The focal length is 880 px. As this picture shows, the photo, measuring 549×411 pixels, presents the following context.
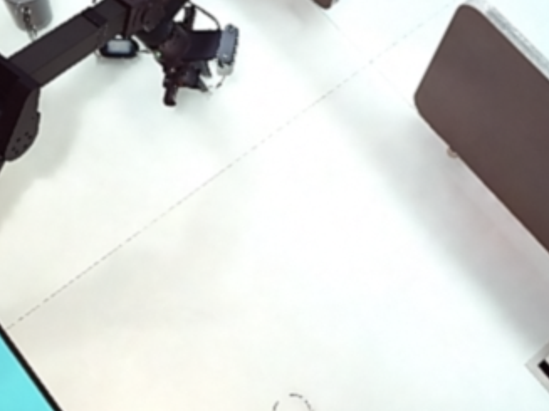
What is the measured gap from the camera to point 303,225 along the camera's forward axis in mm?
1326

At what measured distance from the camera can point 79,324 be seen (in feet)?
4.116

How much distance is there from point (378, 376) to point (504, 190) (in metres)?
0.333

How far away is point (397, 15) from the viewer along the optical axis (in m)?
1.455

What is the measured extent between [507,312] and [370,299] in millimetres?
205

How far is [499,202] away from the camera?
1.361 meters

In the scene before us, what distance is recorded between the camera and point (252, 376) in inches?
49.18

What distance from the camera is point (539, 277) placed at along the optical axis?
1327mm

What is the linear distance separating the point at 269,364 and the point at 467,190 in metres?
0.410

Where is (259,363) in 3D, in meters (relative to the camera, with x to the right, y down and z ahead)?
(-0.022, 0.223, 1.256)

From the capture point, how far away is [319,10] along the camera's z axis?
4.749ft

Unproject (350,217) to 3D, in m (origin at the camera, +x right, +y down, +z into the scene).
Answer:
(0.115, 0.017, 1.335)

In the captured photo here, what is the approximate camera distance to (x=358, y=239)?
1.325 meters

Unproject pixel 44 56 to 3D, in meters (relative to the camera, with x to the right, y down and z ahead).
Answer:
(-0.272, -0.177, 1.023)

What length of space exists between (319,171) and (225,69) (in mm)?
227

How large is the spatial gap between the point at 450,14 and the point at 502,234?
0.388 metres

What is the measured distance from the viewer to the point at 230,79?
1.395 meters
